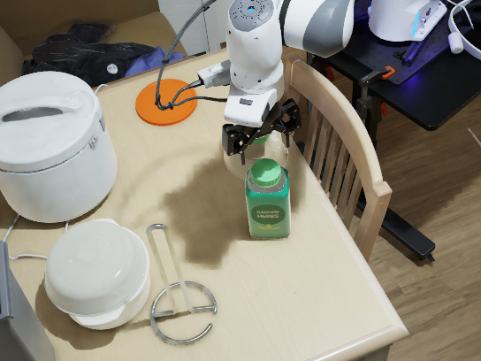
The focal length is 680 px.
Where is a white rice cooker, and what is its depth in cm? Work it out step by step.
Position in the image: (44, 133)
Edge pixels: (4, 84), (94, 207)
Span in pixels = sqrt((94 - 4)^2 + (207 - 84)^2) = 152 px
Physical span ≈ 33.0 cm
Distance from the camera = focal length * physical span / span in pixels = 680 * 33.0 / 152 = 147.6 cm
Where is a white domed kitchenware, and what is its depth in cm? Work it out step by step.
Position in the image: (88, 286)
Edge pixels: (45, 268), (145, 268)
Span in pixels = 145 - 45 = 100 px
Physical span ≈ 19.0 cm
Distance from the camera = focal length * physical span / span in pixels = 680 * 19.0 / 100 = 129.2 cm
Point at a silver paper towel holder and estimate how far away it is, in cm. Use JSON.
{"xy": [185, 294], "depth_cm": 129.8}
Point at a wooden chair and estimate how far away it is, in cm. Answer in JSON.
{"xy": [349, 134], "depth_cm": 153.0}
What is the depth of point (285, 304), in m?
1.354
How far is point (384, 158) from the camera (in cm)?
254.7
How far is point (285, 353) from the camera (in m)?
1.290
